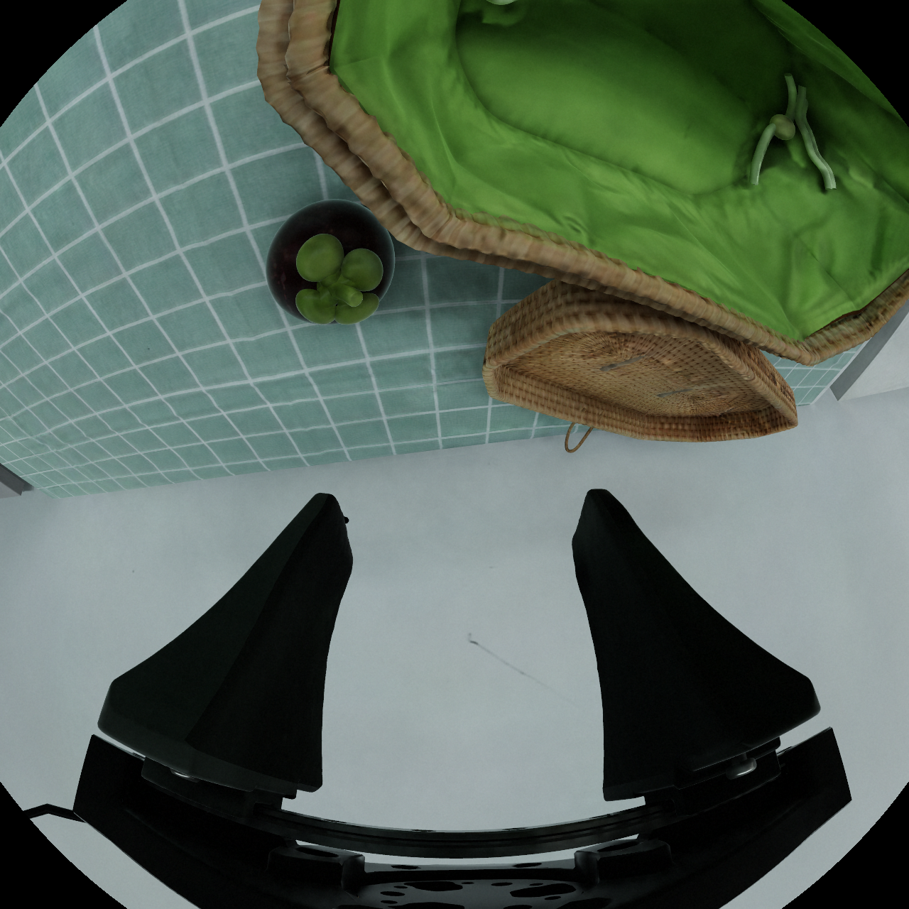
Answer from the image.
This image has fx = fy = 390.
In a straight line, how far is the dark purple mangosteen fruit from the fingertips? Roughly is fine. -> My estimate: 5 inches.
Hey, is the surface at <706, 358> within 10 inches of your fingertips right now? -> Yes.
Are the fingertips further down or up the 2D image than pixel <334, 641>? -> In the 2D image, the fingertips appear further up.
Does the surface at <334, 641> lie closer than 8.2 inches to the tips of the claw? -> No.
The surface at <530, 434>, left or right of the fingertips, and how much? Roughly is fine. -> It's 3 inches to the right.
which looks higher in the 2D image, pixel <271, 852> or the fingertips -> In the 2D image, the fingertips appear higher than pixel <271, 852>.
